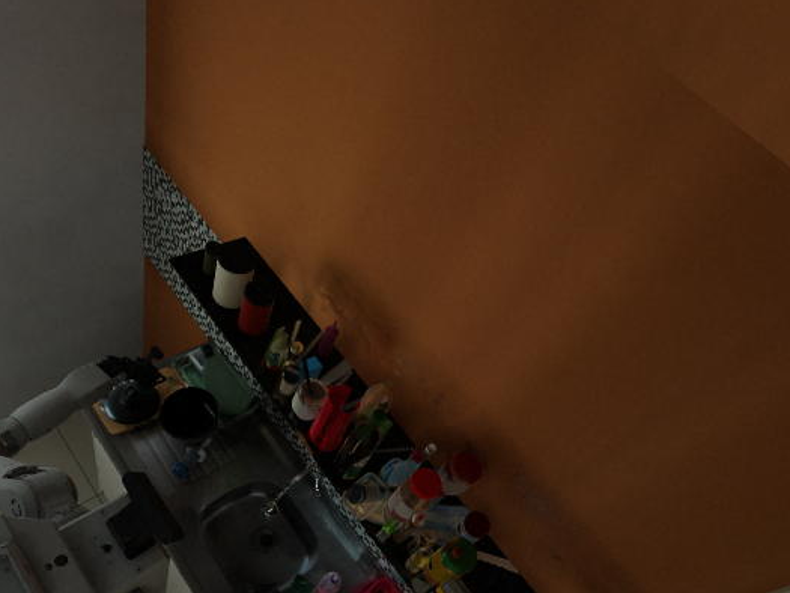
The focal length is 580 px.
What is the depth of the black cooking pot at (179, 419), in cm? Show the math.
True size ≈ 20.8 cm
Edges: (159, 414), (219, 414)
Size in pixels = 219 - 159 = 60 px
Depth = focal length · true size / size in pixels = 580 · 20.8 / 60 = 201.1 cm
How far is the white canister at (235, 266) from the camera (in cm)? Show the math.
True size ≈ 18.8 cm
Edges: (230, 308), (239, 244)
Size in pixels = √((239 - 230)² + (308 - 244)²) = 65 px
Depth = focal length · true size / size in pixels = 580 · 18.8 / 65 = 167.8 cm
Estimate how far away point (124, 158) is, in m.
2.166
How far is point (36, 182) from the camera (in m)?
2.014
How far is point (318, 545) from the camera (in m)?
2.084
